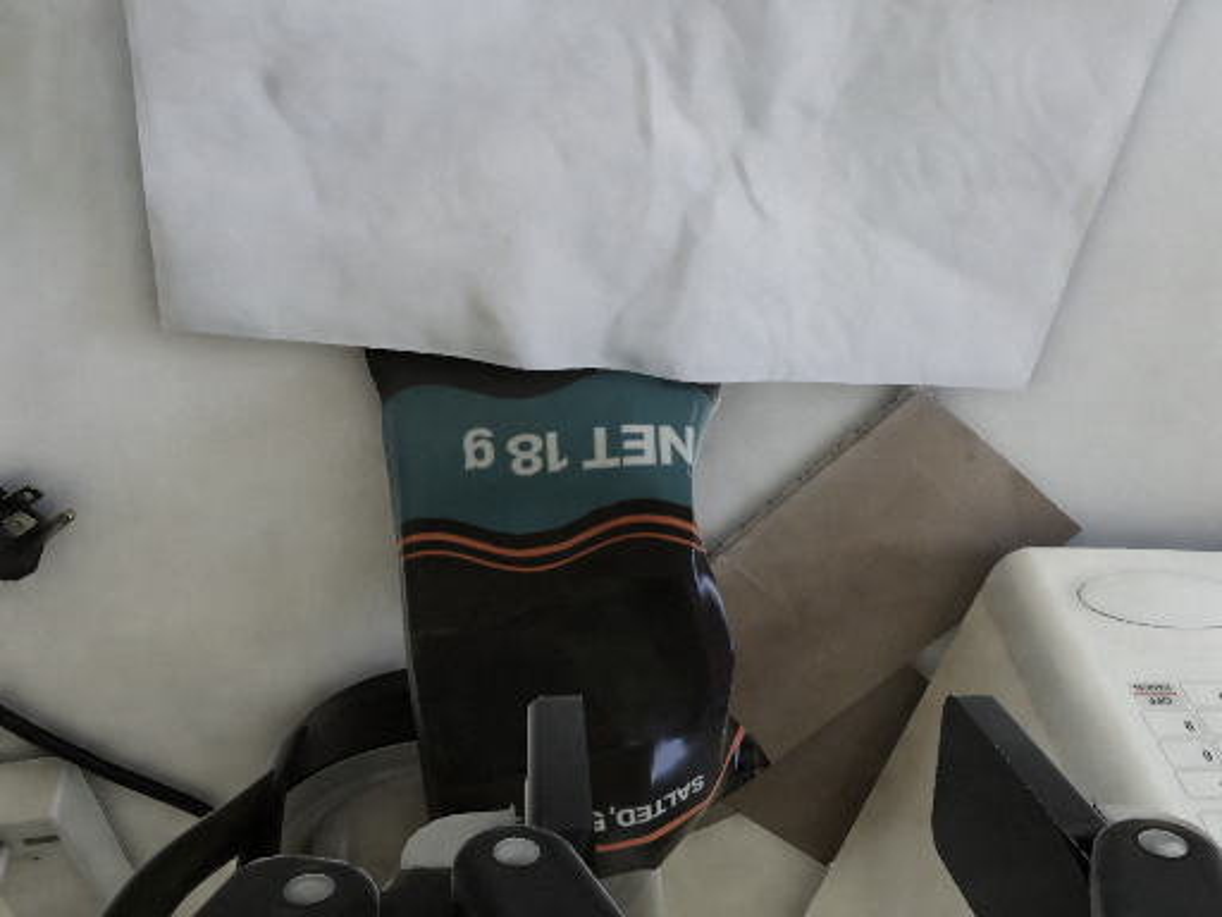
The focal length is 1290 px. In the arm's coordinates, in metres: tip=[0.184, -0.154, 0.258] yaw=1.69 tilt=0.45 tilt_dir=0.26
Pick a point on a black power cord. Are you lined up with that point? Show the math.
Black power cord: pixel (56, 746)
Spot straight below the gripper: (586, 64)
Gap right in the picture ≈ -0.193 m
Gap up in the picture ≈ -0.267 m
Picture right, in the arm's axes = (cos(yaw), sin(yaw)) = (cos(1.69), sin(1.69)) = (-0.119, 0.993)
Picture up, in the arm's axes = (-sin(yaw), cos(yaw)) = (-0.993, -0.119)
Move = gap right × picture right + gap up × picture up = -0.193 × (-0.119, 0.993) + (-0.267) × (-0.993, -0.119) = (0.288, -0.160) m
Target = tip + move = (0.184, -0.154) + (0.288, -0.160) = (0.472, -0.314) m
Distance to move = √(0.288² + (-0.160)²) = 0.329 m
Lined up (within 0.02 m)? 0.329 ≥ 0.02, so no
